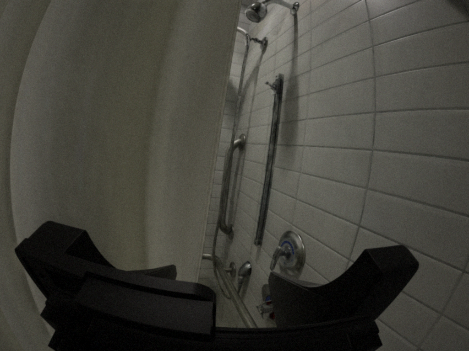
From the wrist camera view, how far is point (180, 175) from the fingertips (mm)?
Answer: 106 millimeters
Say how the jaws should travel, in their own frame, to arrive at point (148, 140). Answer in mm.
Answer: 78 millimeters to the left, 83 millimeters up, 88 millimeters forward
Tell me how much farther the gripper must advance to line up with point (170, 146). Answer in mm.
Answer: 98 millimeters
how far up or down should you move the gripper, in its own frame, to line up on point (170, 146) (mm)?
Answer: 74 millimeters up
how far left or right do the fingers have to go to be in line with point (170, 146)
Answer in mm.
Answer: 58 millimeters to the left
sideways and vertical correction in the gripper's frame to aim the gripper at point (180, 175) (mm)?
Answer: 47 millimeters to the left, 46 millimeters up
